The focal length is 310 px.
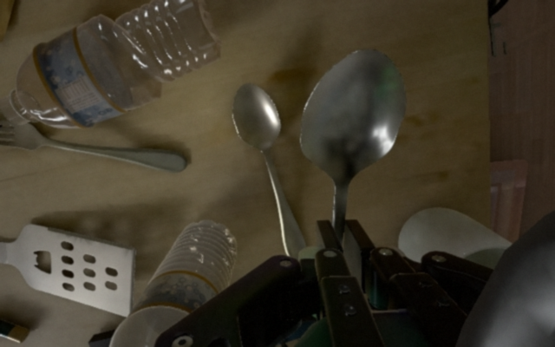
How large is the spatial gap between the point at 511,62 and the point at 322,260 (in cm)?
144.3

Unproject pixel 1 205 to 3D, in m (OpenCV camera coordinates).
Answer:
(-0.284, 0.033, 0.314)

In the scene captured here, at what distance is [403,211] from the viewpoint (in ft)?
1.067

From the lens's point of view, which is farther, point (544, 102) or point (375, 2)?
point (544, 102)

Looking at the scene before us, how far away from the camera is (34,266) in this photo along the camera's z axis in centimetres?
33.0

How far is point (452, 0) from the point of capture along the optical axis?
0.273 metres

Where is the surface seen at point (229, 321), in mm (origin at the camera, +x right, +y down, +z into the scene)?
(-14, 41, 86)

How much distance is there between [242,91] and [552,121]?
1.496 meters

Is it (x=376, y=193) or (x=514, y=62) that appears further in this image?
(x=514, y=62)

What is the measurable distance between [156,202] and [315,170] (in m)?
0.167

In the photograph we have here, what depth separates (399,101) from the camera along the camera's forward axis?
119 millimetres

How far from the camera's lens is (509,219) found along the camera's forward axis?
133.6 centimetres

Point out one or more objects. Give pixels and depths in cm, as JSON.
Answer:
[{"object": "metal fork", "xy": [25, 134], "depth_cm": 29.3}, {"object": "metal spoon", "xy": [359, 115], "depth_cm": 13.4}, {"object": "slotted metal spatula", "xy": [97, 247], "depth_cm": 31.1}, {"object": "clear plastic bottle", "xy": [124, 77], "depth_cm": 23.7}]

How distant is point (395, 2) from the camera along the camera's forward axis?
0.272m

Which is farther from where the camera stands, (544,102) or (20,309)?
(544,102)

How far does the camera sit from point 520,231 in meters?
1.357

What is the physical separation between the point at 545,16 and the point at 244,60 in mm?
1405

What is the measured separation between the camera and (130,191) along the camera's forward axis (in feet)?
1.028
